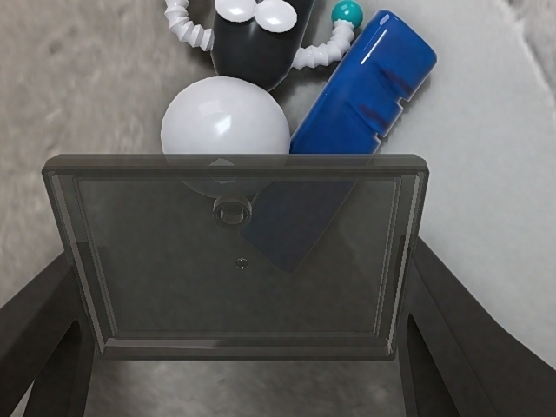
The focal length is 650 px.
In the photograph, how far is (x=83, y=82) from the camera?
12.7 centimetres

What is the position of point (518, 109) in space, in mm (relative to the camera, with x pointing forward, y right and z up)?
(133, 49, 20)

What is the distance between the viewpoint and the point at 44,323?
10.2cm

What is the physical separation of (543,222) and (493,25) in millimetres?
42

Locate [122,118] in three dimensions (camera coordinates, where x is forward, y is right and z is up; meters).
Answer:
(0.128, -0.031, 0.018)

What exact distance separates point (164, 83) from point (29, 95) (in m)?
0.03

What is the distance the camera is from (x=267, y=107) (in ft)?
0.36

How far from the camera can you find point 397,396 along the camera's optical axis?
13.8 centimetres

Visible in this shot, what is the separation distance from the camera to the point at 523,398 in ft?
0.25

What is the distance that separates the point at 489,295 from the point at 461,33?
0.178 feet

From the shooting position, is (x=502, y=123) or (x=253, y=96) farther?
(x=502, y=123)

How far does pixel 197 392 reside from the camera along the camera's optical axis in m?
0.14

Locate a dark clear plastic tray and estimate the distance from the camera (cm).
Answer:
(336, 248), 11.7 cm

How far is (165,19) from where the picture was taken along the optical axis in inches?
4.91

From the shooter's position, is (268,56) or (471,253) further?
(471,253)

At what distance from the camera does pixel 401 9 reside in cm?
12.8

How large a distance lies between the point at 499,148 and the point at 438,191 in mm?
15

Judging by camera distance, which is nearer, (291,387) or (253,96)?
(253,96)
